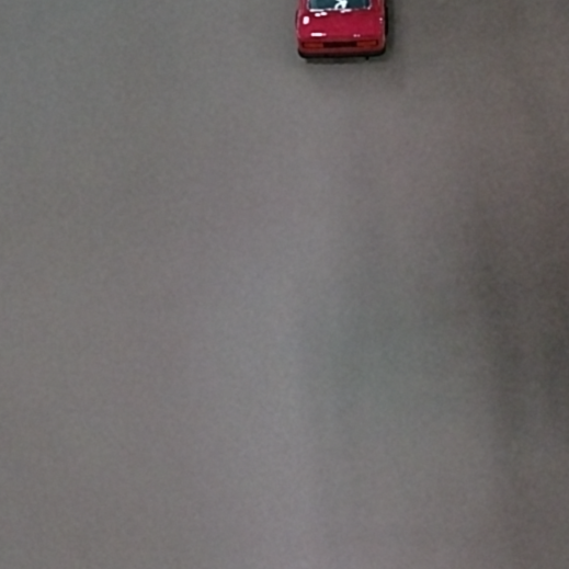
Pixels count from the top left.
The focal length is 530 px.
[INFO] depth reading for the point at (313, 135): 26.6 centimetres
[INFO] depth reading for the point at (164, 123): 28.3 centimetres
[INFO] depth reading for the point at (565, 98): 24.4 centimetres
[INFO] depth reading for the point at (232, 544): 24.6 centimetres
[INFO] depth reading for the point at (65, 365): 27.6 centimetres
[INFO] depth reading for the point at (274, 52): 27.7 centimetres
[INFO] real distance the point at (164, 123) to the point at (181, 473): 18.5 centimetres
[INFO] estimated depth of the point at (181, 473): 25.5 centimetres
